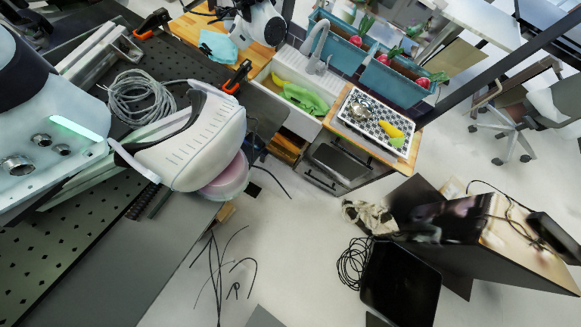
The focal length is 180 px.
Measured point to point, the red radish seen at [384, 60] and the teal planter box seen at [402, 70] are 10.7 centimetres apart.
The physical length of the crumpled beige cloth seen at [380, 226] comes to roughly 37.8 centimetres.
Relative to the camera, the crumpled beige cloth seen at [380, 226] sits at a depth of 117.0 centimetres.
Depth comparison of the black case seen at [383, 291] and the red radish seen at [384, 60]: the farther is the black case.
